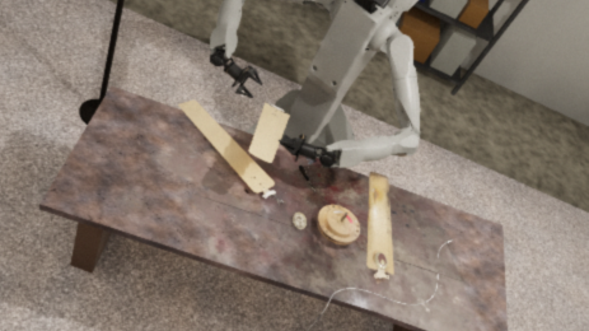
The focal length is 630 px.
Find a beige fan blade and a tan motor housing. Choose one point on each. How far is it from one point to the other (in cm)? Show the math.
Beige fan blade: pixel (272, 120), depth ~ 278.0 cm
Tan motor housing: pixel (333, 225), depth ~ 263.7 cm
Difference across the image ~ 53.6 cm
Depth difference = 278.0 - 263.7 = 14.3 cm
Distance = sqrt(difference across the image**2 + depth difference**2) = sqrt(53.6**2 + 14.3**2) = 55.5 cm
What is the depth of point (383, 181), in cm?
300.9
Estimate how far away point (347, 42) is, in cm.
281.1
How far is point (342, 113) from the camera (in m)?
3.560
